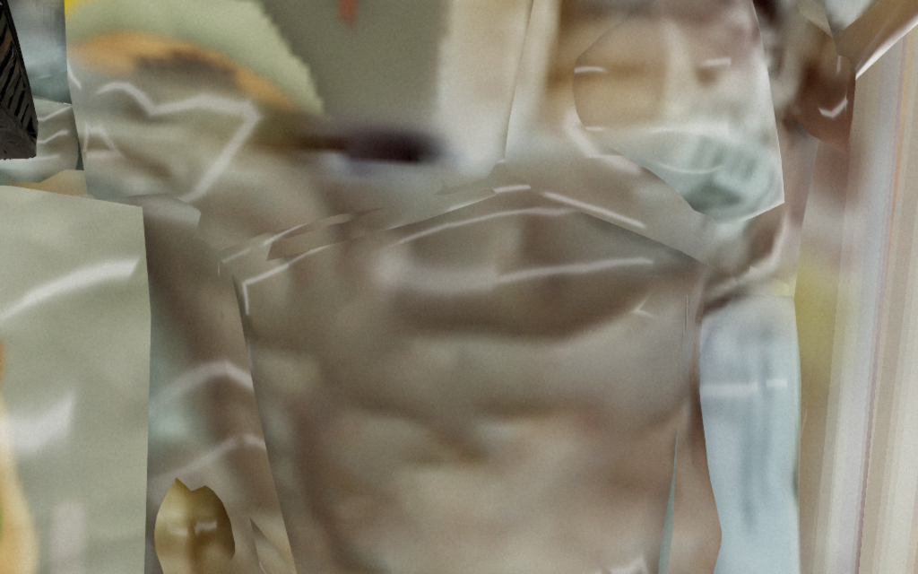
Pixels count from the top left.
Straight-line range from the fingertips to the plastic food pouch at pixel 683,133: 13.6 centimeters.
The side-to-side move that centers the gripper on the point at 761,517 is 14.1 centimeters right.
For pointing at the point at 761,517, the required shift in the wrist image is down.
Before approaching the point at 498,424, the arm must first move 8.4 centimeters right and 0.2 centimeters up.
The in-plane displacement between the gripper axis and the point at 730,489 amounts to 13.4 centimeters right and 1.2 centimeters down.
